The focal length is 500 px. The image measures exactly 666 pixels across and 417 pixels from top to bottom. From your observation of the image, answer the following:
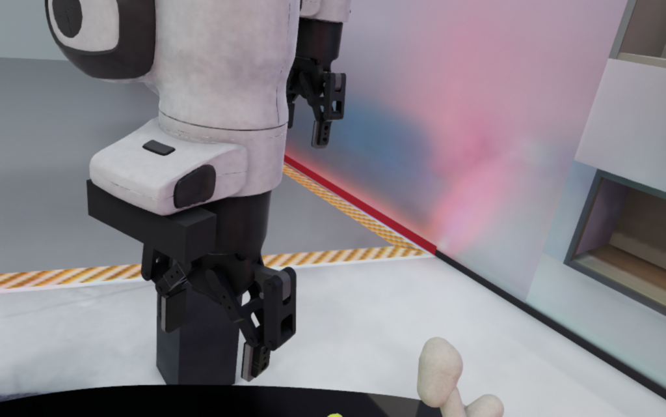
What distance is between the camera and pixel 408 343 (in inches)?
57.04

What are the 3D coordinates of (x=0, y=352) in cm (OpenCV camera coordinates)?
(-78.6, 34.0, 119.0)

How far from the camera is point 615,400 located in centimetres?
135.1

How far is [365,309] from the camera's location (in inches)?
62.10

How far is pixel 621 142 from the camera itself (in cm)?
139.2

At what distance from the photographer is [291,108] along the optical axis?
74.1 cm

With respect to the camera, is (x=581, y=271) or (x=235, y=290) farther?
(x=581, y=271)

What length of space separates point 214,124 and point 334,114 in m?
0.349

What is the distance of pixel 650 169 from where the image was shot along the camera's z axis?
134.3cm

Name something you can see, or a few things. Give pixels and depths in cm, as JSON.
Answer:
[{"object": "beige figure sculpture", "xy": [434, 358], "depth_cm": 43.9}]

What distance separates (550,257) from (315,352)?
0.813 m

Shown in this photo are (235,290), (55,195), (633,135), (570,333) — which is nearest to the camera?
(235,290)

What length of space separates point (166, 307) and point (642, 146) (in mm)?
1361

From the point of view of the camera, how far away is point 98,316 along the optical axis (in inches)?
53.67

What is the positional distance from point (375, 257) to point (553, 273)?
2.045 ft

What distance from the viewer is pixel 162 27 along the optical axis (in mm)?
303

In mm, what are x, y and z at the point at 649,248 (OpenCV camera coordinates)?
(1025, 130, 1631)

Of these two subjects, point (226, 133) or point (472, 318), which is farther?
point (472, 318)
